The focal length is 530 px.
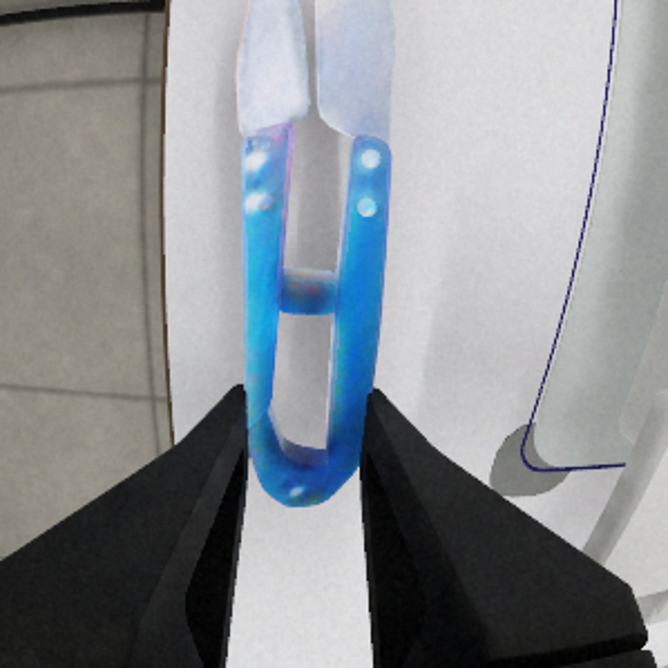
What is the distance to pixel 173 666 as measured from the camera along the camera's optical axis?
0.167ft

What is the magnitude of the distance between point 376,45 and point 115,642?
0.302 feet

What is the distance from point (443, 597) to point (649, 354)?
128mm

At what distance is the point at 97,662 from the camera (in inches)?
1.42

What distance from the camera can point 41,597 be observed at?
4.1cm

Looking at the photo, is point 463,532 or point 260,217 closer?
point 463,532

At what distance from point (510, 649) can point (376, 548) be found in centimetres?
5.9

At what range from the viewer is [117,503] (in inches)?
2.35

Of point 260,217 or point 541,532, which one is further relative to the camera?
point 260,217

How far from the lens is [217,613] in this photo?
0.285 ft

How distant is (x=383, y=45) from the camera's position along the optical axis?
0.082m

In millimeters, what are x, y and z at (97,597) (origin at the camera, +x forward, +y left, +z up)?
(42, 22, -25)

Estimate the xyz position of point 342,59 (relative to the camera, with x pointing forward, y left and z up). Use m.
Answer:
(0.082, -0.002, 0.047)

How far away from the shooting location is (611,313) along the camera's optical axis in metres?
0.140

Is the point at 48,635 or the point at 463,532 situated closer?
the point at 48,635

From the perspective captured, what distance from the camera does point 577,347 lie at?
5.67 inches

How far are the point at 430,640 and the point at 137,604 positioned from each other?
1.41 inches
